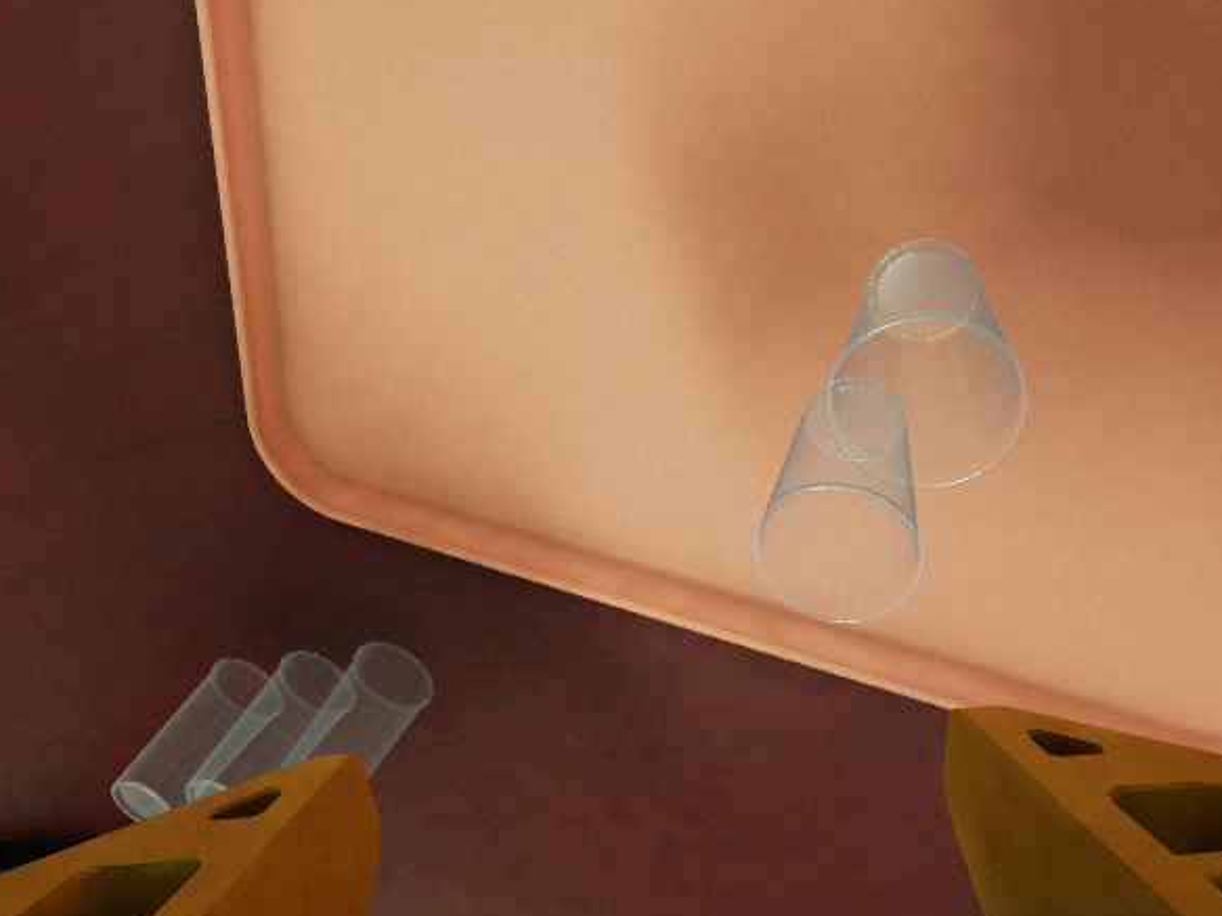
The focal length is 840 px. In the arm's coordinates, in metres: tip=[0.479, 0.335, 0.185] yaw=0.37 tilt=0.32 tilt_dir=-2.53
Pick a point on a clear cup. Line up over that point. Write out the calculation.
Clear cup: at (898, 388)
Where the gripper would land: (791, 340)
Gap right in the image ≈ 0.025 m
Gap up in the image ≈ 0.000 m
Image right, in the arm's axes = (cos(yaw), sin(yaw)) = (cos(0.37), sin(0.37)) = (0.932, 0.362)
Image up, in the arm's axes = (-sin(yaw), cos(yaw)) = (-0.362, 0.932)
Move = gap right · image right + gap up · image up = 0.025 · (0.932, 0.362) + 0.000 · (-0.362, 0.932) = (0.023, 0.009) m
Goal = tip + move = (0.479, 0.335) + (0.023, 0.009) = (0.502, 0.344) m
Length of the move = √(0.023² + 0.009²) = 0.025 m
Lined up before moving (within 0.02 m)? 0.025 ≥ 0.02, so no
